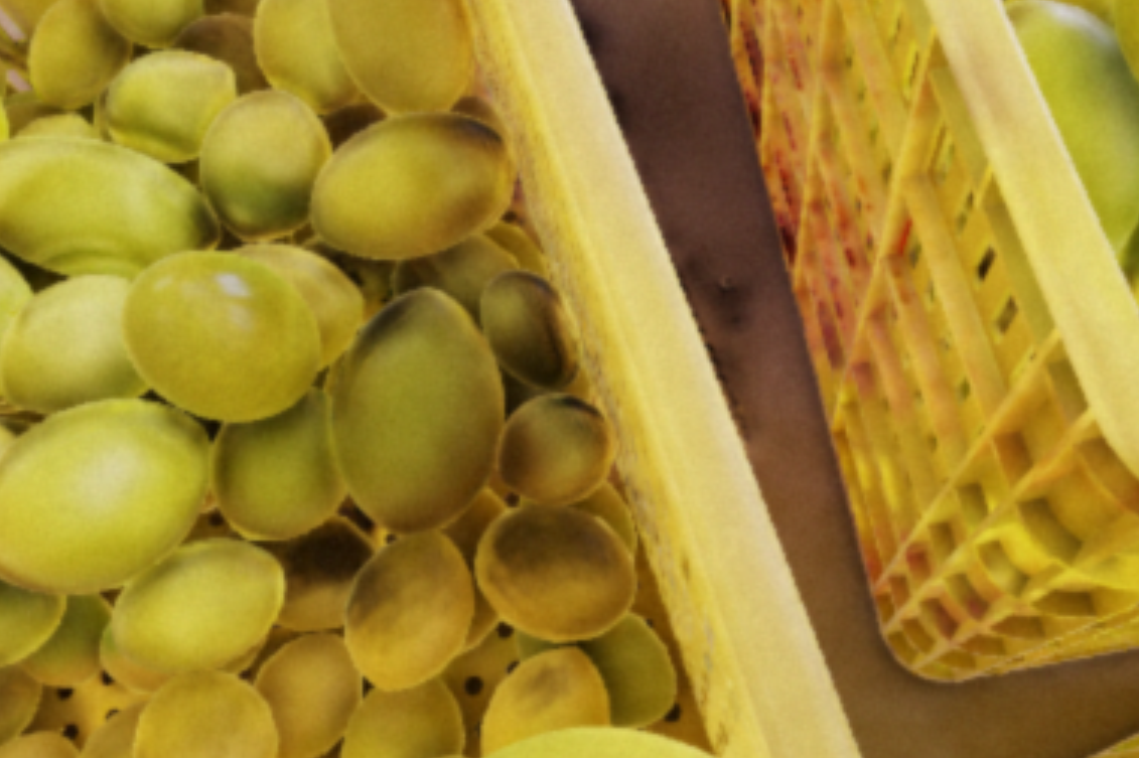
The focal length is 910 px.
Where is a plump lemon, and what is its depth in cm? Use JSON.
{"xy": [86, 478], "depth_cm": 28.7}
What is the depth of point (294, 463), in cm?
32.6
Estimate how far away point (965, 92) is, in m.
0.183
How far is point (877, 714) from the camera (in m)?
0.395
